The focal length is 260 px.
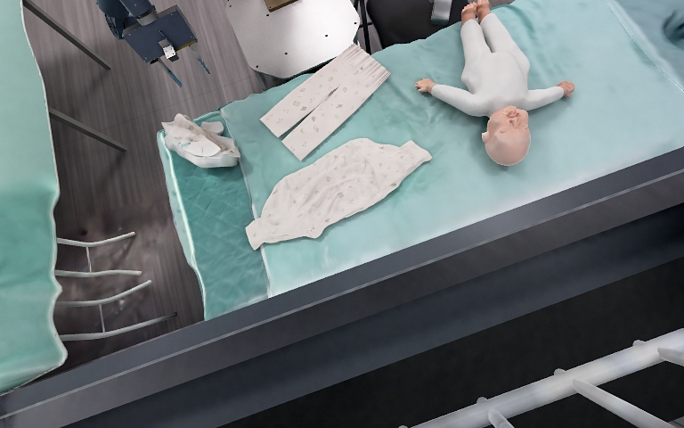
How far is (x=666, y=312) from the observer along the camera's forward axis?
116.9 cm

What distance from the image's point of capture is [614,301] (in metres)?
1.190

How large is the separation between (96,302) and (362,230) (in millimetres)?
1354

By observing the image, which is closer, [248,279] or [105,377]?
[105,377]

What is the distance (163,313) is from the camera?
1.365 metres

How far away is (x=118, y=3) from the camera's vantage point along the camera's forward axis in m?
0.702

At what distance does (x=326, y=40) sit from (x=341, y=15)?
143 mm

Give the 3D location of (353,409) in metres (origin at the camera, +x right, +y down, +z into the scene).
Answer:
(0.050, 0.873, 1.175)

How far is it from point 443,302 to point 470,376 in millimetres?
1180

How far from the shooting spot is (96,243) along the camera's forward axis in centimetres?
132.9

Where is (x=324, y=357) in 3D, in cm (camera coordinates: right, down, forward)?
(-1.9, 15.3, 28.1)

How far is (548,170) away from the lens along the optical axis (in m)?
0.726

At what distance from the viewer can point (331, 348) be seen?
0.283m

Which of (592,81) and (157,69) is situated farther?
(157,69)

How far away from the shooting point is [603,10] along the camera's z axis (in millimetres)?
800

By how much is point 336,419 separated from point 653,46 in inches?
68.27

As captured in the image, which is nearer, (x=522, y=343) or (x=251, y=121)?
(x=251, y=121)
